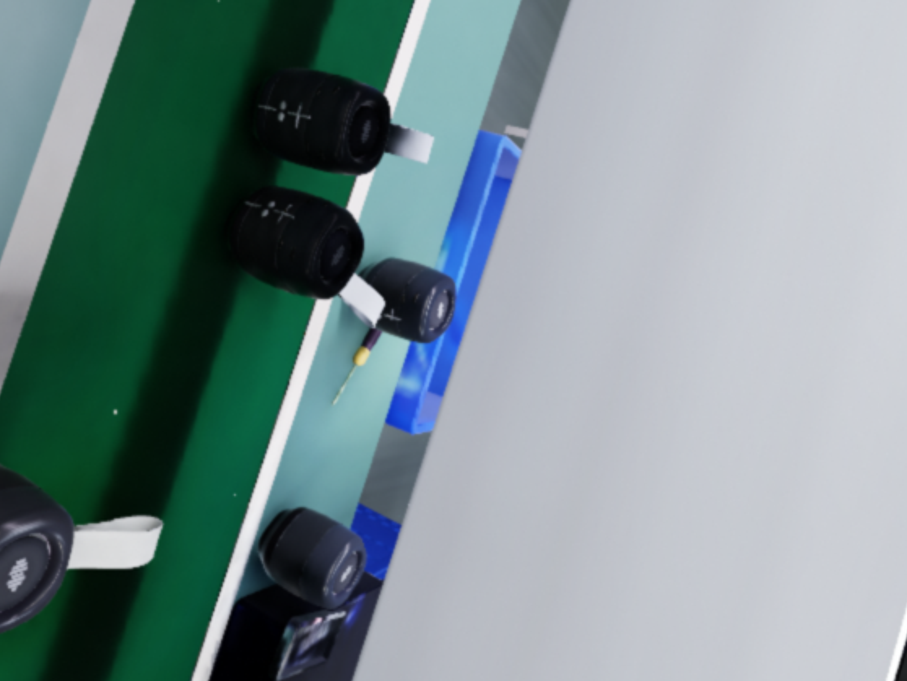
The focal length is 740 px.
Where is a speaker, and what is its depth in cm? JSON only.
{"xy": [332, 572], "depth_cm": 106.3}
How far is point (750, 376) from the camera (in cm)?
56.4
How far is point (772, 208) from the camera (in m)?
0.569
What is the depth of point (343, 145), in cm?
81.1
